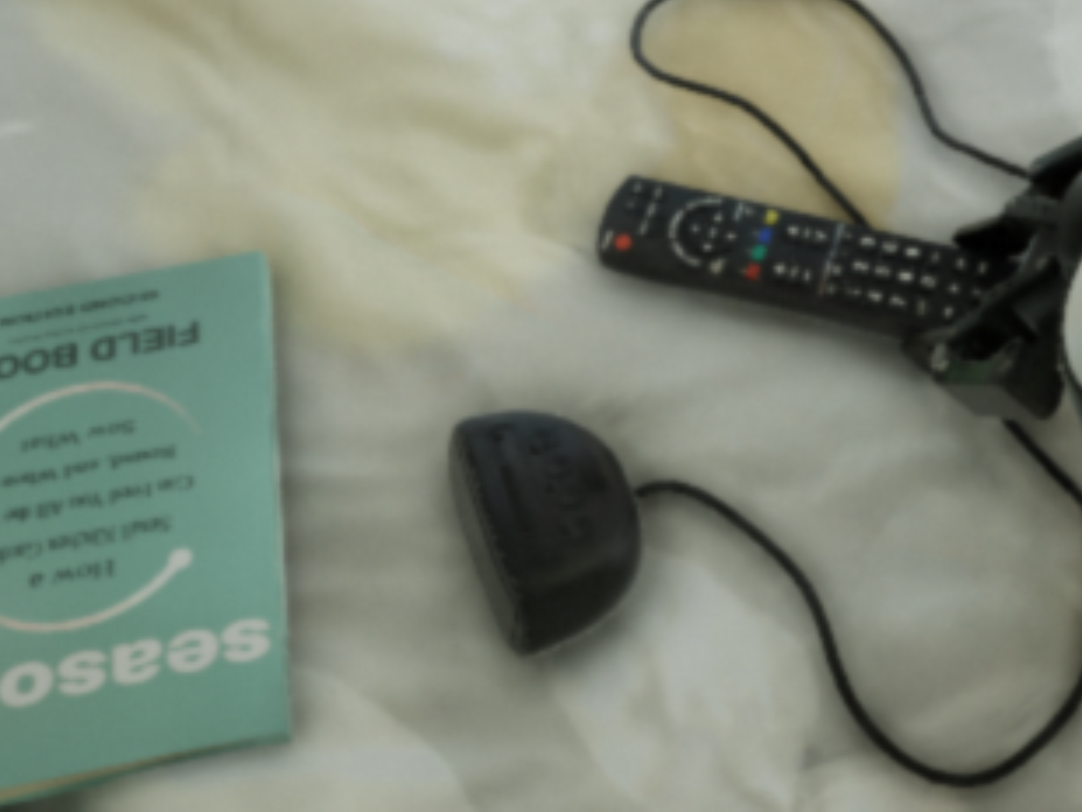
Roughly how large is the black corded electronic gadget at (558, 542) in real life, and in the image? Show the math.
Physical span ≈ 9.8 cm
Edge pixels: (514, 409), (588, 629)
Span in the image = √((588 - 514)² + (629 - 409)²) = 232 px
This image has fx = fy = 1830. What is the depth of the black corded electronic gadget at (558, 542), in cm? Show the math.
Distance from the camera = focal length · physical span / span in the image = 1830 · 9.8 / 232 = 77.3 cm
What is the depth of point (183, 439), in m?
0.78
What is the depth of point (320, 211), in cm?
87.3
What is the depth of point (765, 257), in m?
0.84
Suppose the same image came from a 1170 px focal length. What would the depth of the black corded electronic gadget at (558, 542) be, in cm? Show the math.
Distance from the camera = focal length · physical span / span in the image = 1170 · 9.8 / 232 = 49.4 cm
